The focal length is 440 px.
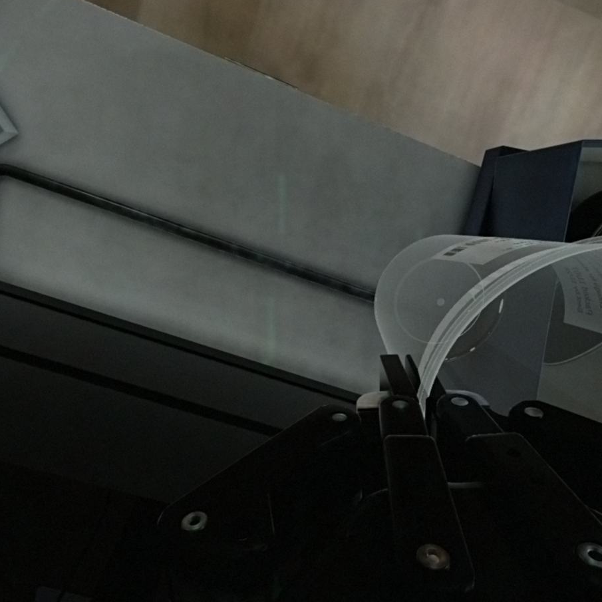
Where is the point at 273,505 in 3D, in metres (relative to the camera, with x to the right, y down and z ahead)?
(-0.006, 0.045, 0.095)

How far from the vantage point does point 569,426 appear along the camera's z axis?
0.108 meters

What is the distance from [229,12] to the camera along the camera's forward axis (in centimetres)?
90.5

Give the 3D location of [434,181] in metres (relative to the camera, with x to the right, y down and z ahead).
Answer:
(0.131, -0.118, 0.431)

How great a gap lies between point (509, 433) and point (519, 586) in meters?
0.037

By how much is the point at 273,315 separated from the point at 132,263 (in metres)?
0.155

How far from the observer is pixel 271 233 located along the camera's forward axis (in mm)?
444

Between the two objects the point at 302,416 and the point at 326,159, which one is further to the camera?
the point at 326,159

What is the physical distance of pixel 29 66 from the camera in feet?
1.314

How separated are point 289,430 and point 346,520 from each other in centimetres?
3.1

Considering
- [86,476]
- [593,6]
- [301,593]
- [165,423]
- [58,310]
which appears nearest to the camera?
[301,593]

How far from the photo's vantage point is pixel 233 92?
16.04 inches

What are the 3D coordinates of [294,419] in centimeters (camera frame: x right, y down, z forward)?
(-0.6, 10.2, 37.2)

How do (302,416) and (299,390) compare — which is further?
(299,390)

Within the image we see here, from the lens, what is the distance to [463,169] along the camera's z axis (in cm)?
42.8

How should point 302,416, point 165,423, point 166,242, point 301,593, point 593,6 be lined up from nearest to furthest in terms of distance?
point 301,593 < point 165,423 < point 302,416 < point 166,242 < point 593,6

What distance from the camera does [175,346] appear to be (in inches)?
16.41

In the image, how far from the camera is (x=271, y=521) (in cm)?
8.4

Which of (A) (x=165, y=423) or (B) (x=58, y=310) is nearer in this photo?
(A) (x=165, y=423)

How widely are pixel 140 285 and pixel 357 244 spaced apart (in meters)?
0.230

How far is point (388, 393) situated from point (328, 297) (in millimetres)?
325

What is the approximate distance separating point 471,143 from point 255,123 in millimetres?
728

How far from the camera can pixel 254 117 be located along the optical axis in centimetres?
41.4
